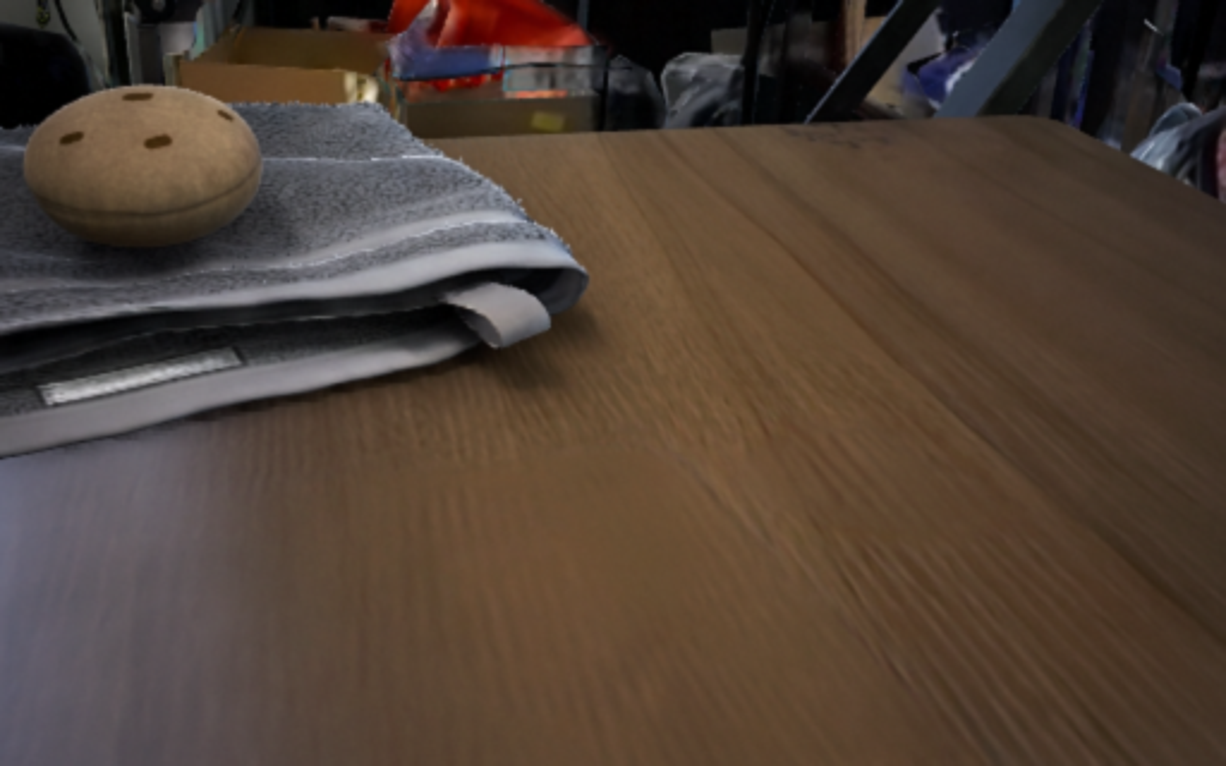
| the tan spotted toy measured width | 5.5 centimetres |
